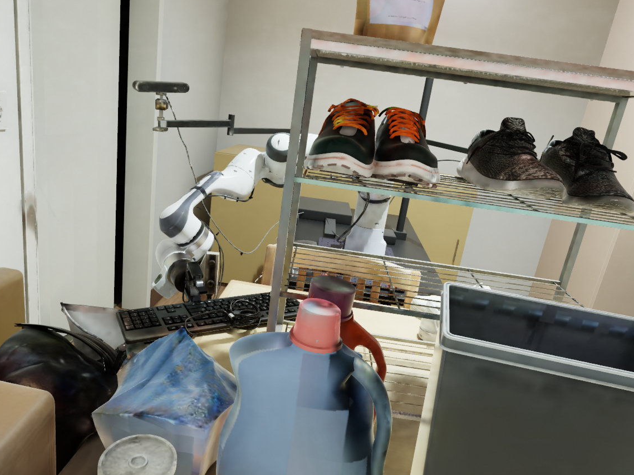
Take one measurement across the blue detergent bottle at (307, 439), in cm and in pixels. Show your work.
Physical size ≈ 21.2 cm
Edges: (221, 430), (388, 449)
Size in the image = √((388 − 221)² + (449 − 430)²) = 168 px
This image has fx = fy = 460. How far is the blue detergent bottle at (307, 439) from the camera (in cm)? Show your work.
Distance = focal length × physical size ÷ size in the image = 460 × 21.2 ÷ 168 = 58.0 cm
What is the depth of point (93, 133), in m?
2.154
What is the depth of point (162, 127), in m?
1.465
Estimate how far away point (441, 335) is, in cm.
42.6
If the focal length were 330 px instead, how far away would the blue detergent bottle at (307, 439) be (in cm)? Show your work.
Distance = focal length × physical size ÷ size in the image = 330 × 21.2 ÷ 168 = 41.6 cm
